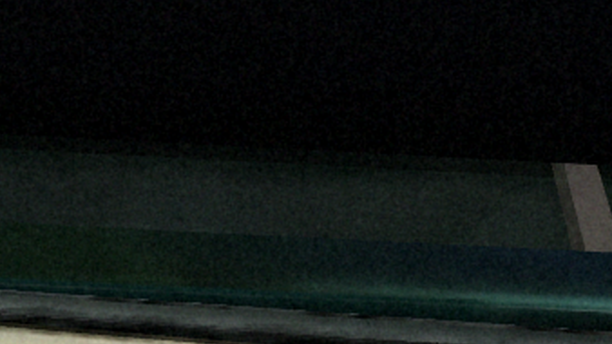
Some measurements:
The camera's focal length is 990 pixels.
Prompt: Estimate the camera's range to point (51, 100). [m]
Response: 1.1 metres

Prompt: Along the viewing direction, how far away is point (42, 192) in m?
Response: 1.4 metres

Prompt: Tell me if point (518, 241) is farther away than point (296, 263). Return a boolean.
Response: true

